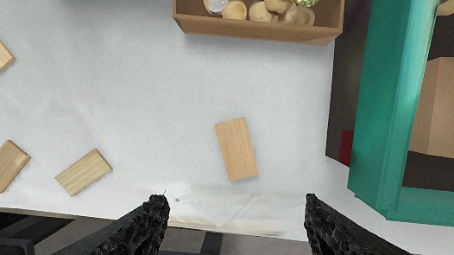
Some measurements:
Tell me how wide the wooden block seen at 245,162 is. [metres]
0.052
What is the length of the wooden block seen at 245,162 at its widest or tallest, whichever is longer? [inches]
3.9
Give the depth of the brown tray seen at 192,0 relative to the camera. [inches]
11.0
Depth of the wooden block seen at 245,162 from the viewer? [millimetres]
297
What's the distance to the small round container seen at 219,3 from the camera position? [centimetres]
27.0
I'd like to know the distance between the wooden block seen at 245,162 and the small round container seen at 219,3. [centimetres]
24.6
